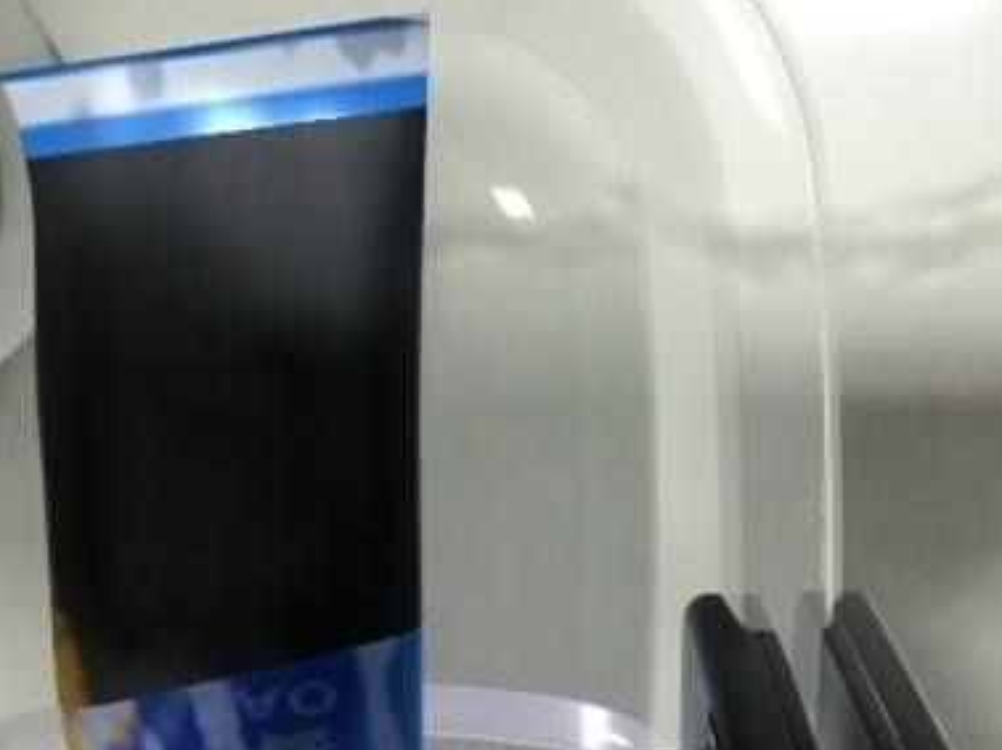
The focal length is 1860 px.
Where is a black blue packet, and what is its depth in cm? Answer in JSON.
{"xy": [192, 581], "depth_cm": 21.4}
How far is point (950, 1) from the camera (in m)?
0.274
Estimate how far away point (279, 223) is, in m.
0.208
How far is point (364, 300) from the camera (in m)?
0.209
